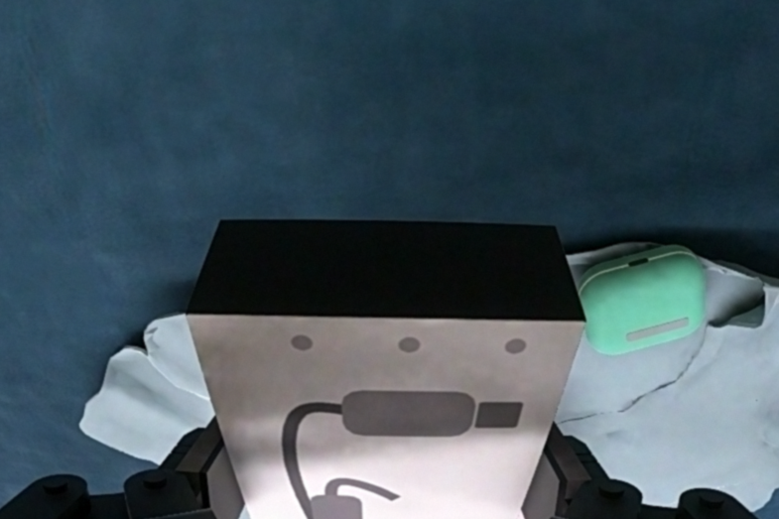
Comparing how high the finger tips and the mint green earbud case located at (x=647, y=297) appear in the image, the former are lower.
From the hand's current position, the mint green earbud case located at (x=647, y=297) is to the right.
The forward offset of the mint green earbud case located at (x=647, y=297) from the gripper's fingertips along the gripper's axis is 8.3 cm.
